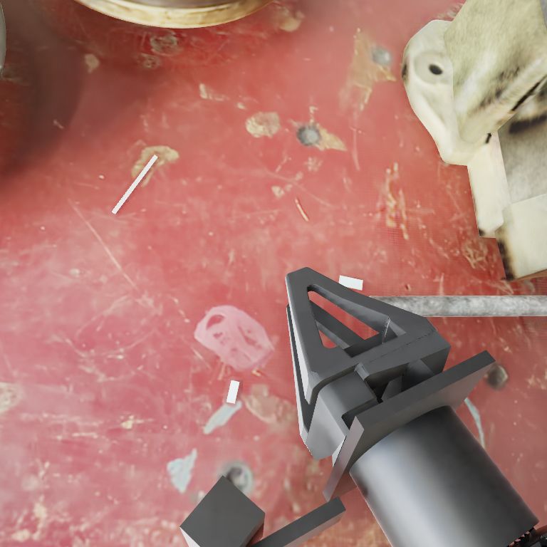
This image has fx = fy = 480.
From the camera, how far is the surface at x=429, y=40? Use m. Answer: 0.380 m.
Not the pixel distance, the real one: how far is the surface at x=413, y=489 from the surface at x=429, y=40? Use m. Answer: 0.339 m.
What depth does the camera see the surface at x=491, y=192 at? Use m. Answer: 0.337 m.
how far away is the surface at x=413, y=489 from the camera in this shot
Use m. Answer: 0.189 m.
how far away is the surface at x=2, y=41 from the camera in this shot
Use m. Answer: 0.271 m.
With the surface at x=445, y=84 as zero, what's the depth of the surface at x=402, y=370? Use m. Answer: -0.145 m.
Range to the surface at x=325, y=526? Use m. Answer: 0.202 m.
